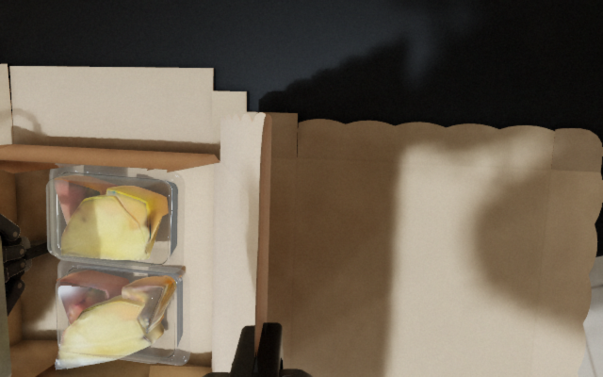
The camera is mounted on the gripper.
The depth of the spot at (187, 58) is 17.7 inches.
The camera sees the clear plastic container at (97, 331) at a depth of 17.2 inches.
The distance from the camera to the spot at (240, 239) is 9.7 inches.
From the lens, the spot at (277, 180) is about 17.4 inches away.
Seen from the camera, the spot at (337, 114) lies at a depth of 16.8 inches.
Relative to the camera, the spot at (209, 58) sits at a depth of 17.5 inches.
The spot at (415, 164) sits 16.4 inches from the camera.
